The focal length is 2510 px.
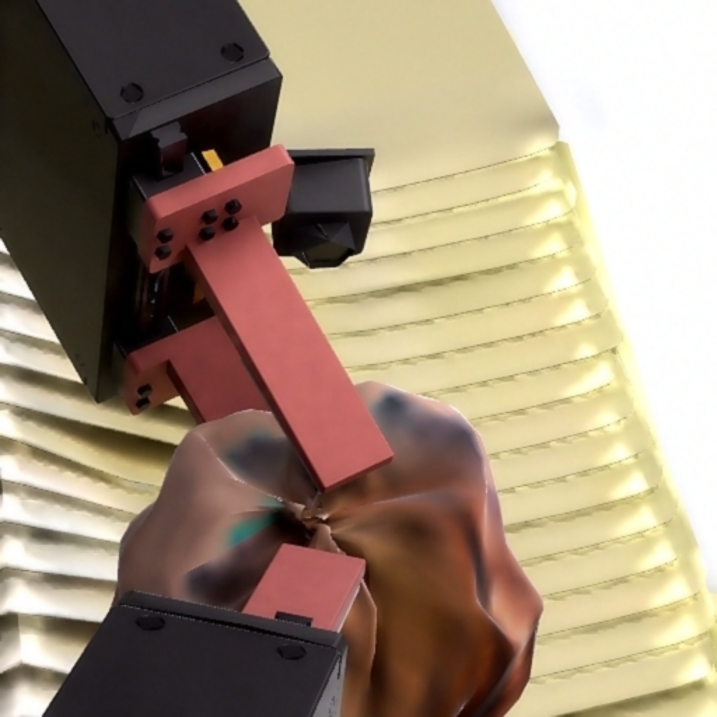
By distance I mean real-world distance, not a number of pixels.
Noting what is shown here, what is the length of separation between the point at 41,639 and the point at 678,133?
0.383 m

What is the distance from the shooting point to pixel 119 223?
610 mm

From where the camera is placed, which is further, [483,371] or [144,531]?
[483,371]

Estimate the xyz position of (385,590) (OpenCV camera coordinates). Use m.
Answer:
(0.006, 0.054, 0.579)

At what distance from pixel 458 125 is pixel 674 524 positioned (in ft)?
0.716

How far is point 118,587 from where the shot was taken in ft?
2.012

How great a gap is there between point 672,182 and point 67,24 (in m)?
0.469

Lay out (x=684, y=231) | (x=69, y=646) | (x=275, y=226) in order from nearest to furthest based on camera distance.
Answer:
(x=275, y=226), (x=69, y=646), (x=684, y=231)

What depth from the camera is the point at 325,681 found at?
44.5 centimetres

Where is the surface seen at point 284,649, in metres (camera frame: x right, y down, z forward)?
(-0.013, 0.053, 0.454)

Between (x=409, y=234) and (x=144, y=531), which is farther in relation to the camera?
(x=409, y=234)

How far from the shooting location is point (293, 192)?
643mm

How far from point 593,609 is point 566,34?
30.9 centimetres

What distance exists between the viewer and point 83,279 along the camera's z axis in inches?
25.73

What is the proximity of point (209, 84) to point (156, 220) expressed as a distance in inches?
1.34

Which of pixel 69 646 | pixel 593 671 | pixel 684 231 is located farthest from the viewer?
pixel 684 231

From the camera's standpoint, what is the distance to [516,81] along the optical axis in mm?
1033

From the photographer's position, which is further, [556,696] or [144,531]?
[556,696]

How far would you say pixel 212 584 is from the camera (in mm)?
583

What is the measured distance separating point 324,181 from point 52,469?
0.223 m

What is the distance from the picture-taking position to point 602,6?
3.552 ft

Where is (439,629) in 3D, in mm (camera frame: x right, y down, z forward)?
(19, 62, 576)

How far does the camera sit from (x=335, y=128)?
1023 mm
